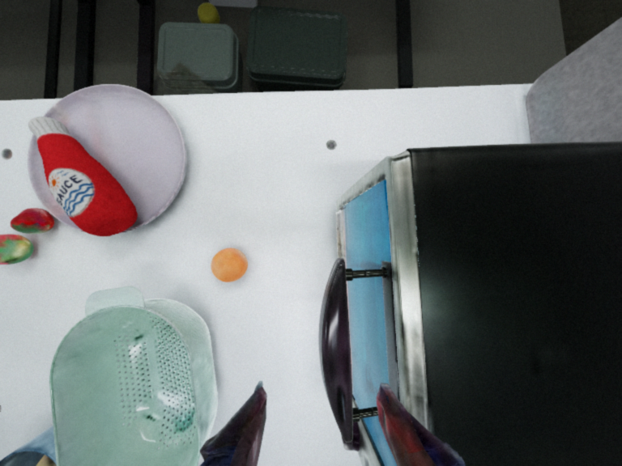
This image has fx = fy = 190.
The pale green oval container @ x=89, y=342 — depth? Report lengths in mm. 277
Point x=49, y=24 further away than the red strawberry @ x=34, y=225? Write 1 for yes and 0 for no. 1
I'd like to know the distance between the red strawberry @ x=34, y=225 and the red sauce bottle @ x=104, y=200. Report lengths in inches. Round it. 6
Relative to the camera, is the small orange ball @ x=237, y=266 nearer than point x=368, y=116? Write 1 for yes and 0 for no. 1
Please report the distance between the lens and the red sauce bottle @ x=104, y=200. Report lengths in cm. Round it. 28
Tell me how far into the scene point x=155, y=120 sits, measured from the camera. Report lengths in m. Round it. 0.35
